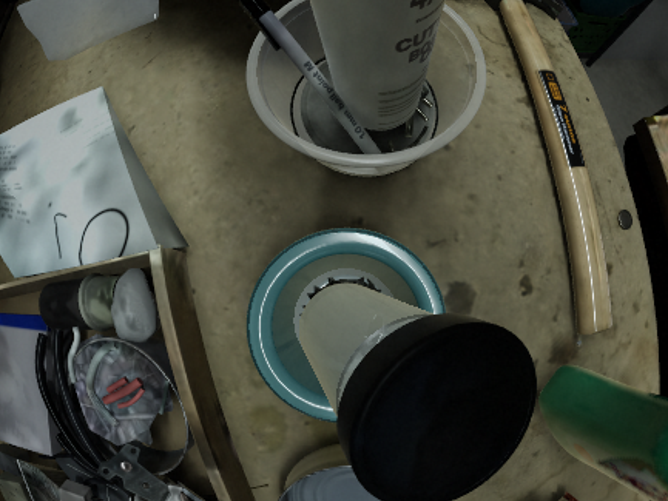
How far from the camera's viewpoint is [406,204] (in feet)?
0.68

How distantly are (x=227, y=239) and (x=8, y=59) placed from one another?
1.239ft

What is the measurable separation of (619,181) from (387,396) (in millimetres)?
259

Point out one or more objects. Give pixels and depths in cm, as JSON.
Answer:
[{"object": "green spray bottle", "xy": [613, 441], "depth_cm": 11.7}, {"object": "white rectangular packet", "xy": [11, 409], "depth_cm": 15.4}, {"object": "white leaflet", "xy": [91, 199], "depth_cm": 18.0}, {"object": "white bottle", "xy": [367, 39], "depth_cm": 10.2}]

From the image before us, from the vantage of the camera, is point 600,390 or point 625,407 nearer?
point 625,407

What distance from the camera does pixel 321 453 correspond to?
18.2cm

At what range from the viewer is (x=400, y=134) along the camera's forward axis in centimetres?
20.6

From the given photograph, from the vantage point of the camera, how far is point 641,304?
19.2 centimetres

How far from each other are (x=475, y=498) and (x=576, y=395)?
3.83 inches

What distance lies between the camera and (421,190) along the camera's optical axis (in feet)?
0.68

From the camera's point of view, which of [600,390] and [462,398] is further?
[600,390]

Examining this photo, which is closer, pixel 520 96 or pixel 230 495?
pixel 230 495

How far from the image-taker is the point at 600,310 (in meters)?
0.17

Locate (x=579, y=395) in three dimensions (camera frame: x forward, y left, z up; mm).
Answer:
(158, -139, -89)

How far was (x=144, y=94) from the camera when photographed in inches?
8.70

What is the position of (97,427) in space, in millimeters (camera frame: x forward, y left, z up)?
(159, 139, -110)

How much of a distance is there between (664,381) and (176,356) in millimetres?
679

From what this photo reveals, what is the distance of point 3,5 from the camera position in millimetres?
234
